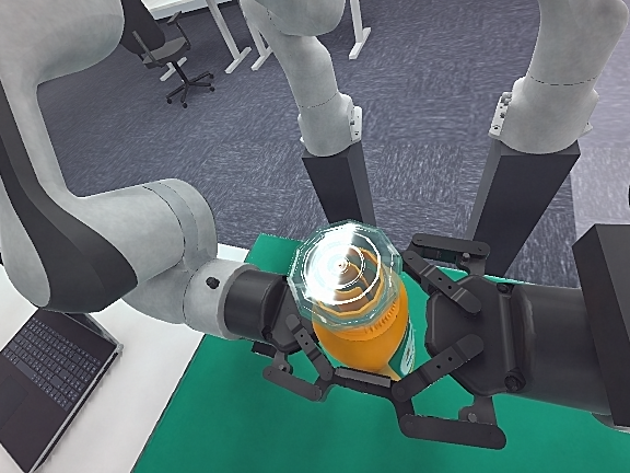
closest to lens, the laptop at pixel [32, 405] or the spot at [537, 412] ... The spot at [537, 412].
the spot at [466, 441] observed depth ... 157 mm.
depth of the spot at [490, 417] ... 165 mm.
